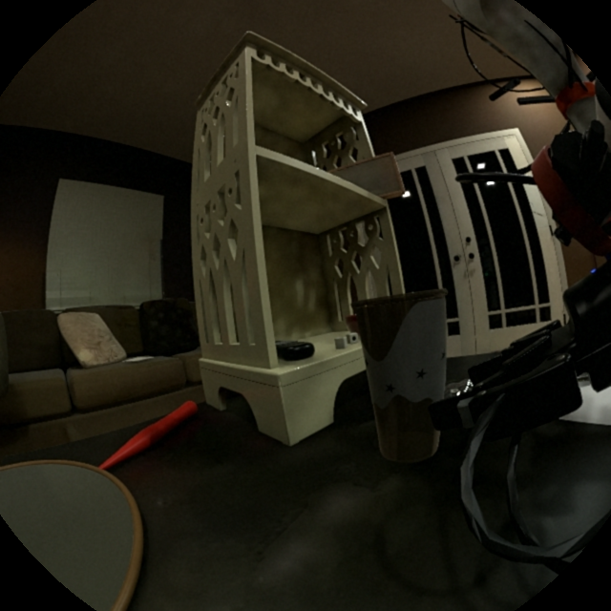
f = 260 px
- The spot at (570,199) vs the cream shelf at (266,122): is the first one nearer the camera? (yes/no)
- yes
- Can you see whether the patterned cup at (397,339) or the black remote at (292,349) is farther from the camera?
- Looks like the black remote.
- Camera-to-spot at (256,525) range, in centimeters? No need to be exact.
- Estimated at 14 cm.
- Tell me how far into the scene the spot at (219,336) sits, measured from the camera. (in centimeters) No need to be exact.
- 42 cm or so.
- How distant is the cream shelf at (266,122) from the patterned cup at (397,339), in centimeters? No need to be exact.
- Roughly 74 cm.
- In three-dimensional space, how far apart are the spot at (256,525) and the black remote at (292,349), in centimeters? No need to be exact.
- I get 22 cm.
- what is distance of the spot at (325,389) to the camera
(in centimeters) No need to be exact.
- Roughly 32 cm from the viewpoint.
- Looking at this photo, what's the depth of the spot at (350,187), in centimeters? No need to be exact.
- Roughly 47 cm from the viewpoint.
